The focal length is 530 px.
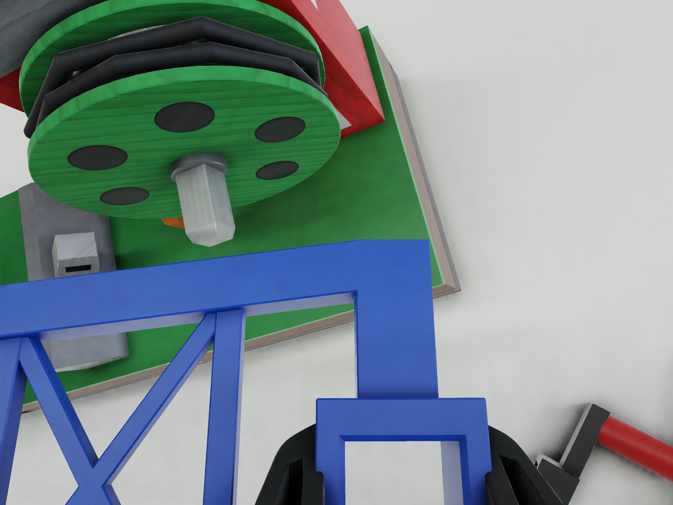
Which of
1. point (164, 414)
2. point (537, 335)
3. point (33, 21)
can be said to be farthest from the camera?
point (164, 414)

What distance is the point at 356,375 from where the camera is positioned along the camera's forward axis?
0.093 meters

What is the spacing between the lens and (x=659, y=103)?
0.740 feet

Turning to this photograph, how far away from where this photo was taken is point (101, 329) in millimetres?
98

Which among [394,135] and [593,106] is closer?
[394,135]

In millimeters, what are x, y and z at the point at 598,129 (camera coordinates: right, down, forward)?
(116, -55, 233)

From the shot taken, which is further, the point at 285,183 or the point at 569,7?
the point at 569,7

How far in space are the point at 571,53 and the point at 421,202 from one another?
0.352ft

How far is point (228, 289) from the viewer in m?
0.096

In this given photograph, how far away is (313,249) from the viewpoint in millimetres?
98

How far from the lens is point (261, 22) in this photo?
128 millimetres

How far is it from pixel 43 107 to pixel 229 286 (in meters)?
0.067

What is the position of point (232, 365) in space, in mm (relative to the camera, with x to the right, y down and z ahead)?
(-19, 20, 94)

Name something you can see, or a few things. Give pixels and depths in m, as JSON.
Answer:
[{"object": "backstay", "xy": [77, 308], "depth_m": 0.095}, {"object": "crank", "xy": [639, 446], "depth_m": 0.202}]

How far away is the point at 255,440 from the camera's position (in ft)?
0.901

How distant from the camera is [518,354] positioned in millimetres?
234

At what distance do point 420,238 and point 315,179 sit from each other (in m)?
0.052

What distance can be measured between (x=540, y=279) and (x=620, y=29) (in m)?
0.117
